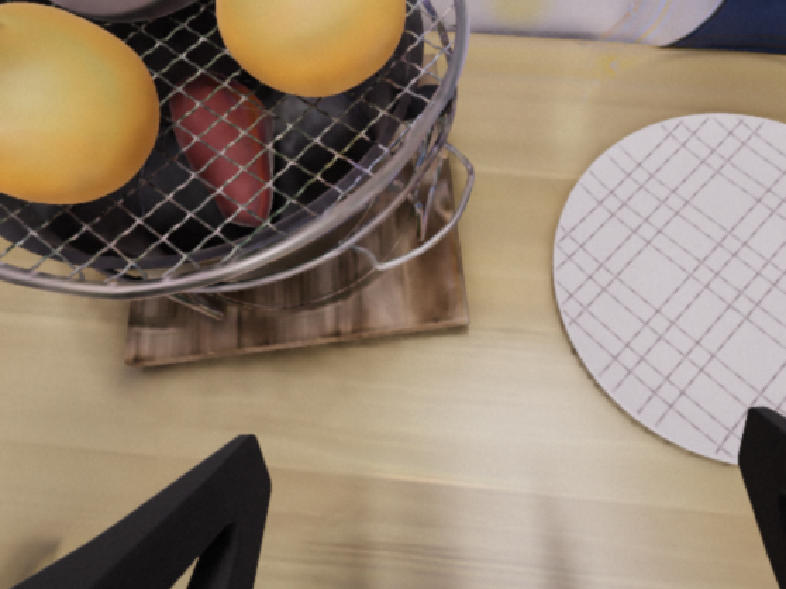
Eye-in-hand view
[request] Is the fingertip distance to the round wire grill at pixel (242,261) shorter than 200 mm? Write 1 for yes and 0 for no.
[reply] 1
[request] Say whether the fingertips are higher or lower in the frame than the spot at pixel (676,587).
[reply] higher
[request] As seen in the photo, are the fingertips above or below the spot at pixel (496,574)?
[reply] above
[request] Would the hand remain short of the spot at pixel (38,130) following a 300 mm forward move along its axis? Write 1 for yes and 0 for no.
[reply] 0
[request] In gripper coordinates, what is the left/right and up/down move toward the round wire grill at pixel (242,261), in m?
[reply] left 0.088 m and down 0.019 m
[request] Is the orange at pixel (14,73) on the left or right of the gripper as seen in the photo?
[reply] left
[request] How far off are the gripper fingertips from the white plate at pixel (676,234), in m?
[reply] 0.339 m
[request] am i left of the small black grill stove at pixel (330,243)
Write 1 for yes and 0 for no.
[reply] 0
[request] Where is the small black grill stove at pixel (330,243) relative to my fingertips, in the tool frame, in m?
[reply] left 0.087 m, down 0.068 m and forward 0.228 m
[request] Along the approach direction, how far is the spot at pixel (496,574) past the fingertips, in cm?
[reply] 13.1 cm
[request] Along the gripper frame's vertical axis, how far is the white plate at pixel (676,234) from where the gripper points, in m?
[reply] down 0.095 m
